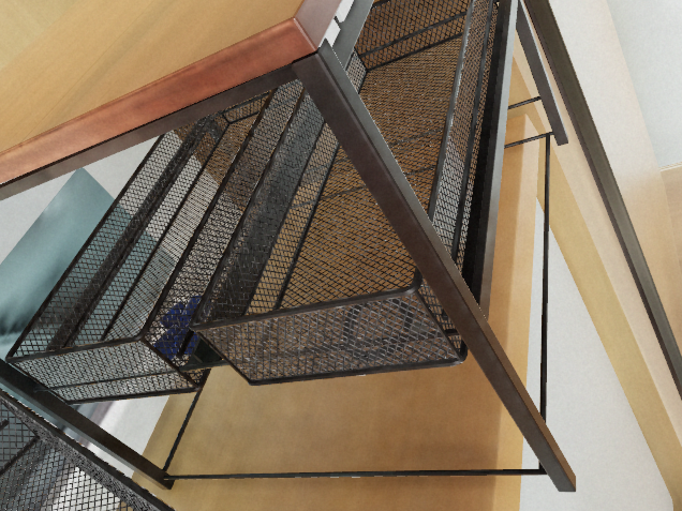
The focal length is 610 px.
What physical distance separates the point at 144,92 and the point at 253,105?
14.61 inches

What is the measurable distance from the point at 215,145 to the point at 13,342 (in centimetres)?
22.7

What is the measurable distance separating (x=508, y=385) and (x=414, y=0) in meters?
0.303

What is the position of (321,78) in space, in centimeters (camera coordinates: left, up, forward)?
(0.5, 4.6, 15.8)

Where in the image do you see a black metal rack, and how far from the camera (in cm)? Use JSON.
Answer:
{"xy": [463, 309], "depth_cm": 21.5}

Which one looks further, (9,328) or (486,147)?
(9,328)

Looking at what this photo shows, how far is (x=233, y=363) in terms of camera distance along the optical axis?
0.957ft

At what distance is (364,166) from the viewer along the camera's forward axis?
0.177 metres

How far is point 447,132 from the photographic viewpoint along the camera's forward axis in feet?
0.910

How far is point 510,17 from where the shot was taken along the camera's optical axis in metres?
0.384

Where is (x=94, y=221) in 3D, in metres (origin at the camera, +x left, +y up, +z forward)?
(0.196, 0.027, 0.489)

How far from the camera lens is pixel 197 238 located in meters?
0.337

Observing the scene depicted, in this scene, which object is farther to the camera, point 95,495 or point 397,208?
point 95,495

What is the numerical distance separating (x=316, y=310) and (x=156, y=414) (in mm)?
319

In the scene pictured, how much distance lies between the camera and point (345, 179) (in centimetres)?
38.8

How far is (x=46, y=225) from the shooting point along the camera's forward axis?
45.2 centimetres

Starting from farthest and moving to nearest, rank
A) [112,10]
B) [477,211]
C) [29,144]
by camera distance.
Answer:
[112,10]
[477,211]
[29,144]

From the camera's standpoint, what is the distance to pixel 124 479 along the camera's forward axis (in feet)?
0.732
